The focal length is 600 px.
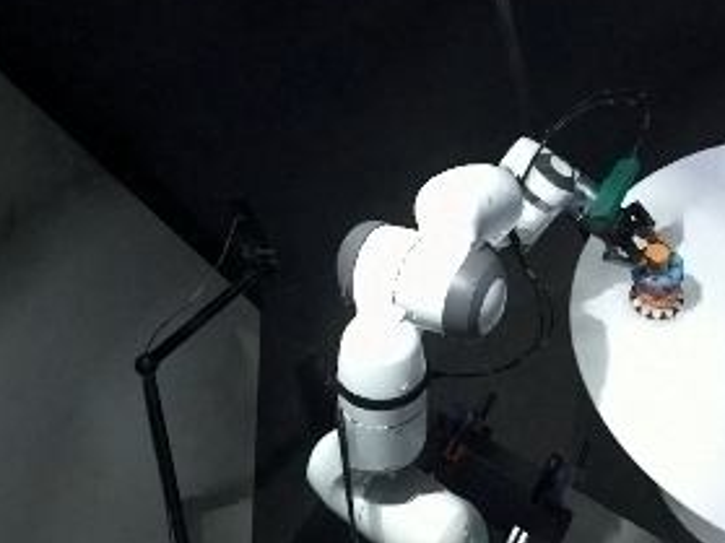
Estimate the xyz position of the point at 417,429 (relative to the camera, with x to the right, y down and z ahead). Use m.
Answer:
(0.068, 0.187, 0.738)

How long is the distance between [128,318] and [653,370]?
5.499 ft

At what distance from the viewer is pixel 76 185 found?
205.1 cm

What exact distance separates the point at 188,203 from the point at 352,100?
2.803 ft

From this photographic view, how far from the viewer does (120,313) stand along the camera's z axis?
2106mm

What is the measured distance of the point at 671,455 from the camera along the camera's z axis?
3.567 feet

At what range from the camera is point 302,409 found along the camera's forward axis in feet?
8.884

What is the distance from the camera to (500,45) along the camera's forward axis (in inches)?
77.13

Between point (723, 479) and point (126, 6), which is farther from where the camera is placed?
point (126, 6)

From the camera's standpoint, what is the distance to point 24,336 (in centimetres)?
172.1

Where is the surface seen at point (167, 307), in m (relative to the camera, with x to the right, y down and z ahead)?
(-0.730, 0.127, 2.360)

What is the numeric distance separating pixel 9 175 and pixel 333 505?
148.7 centimetres

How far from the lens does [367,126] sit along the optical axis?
222.4 centimetres

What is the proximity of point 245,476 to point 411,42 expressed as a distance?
6.004ft

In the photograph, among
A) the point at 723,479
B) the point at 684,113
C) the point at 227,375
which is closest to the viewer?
the point at 723,479

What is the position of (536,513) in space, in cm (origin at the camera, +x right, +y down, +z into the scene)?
(32.1, 43.4, 111.6)

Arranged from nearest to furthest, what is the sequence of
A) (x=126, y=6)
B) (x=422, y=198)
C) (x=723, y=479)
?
(x=422, y=198) < (x=723, y=479) < (x=126, y=6)

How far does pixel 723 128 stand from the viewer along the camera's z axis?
92.79 inches

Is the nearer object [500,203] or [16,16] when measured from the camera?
[500,203]

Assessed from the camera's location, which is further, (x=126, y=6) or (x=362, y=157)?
(x=362, y=157)

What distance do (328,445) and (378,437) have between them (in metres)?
0.168

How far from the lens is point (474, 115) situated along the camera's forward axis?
87.11 inches

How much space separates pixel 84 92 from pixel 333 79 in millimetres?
832
